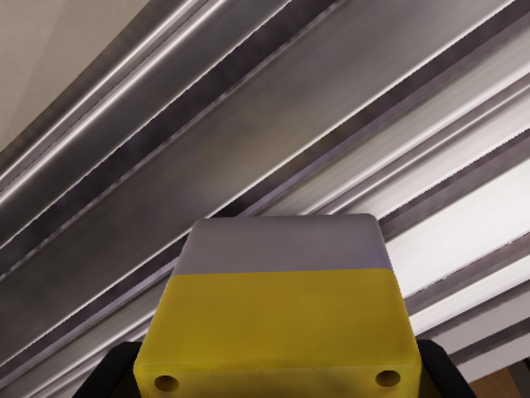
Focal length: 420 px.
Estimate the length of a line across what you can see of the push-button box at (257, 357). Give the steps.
Physical size ≈ 6.8 cm
Endpoints: (137, 357), (421, 357)
Size in pixels = 421 − 137 = 284 px
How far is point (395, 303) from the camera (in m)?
0.114
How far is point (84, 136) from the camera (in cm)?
14.4
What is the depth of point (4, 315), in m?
0.184
